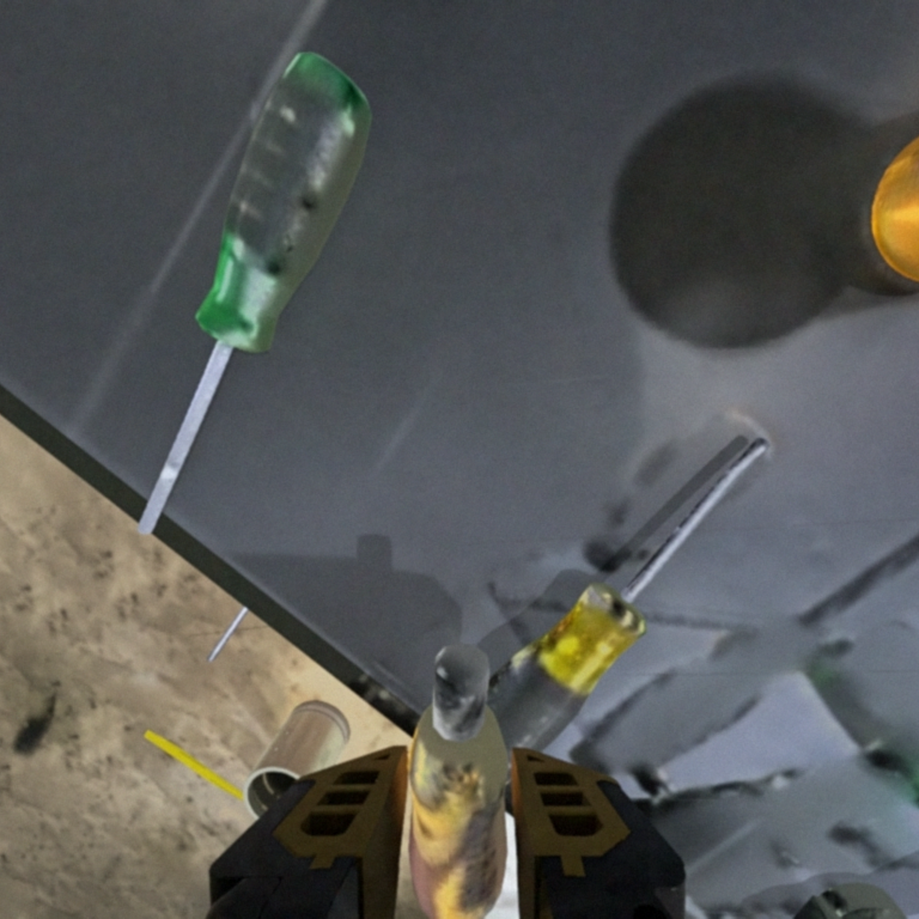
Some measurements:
### so is the black yellow handled screwdriver at column 580, row 638 left of the tool tip or what
Answer yes or no.
no

### so is the green handled screwdriver at column 265, row 263 left of the tool tip or what
Answer yes or no.
yes

### Distance from the jaw tips to the black yellow handled screwdriver at column 580, row 638 along the approach axis? Use mm. Number only.
36

### how far do I still have to push forward to be even with the green handled screwdriver at column 265, row 263
Use mm. Number only.
24

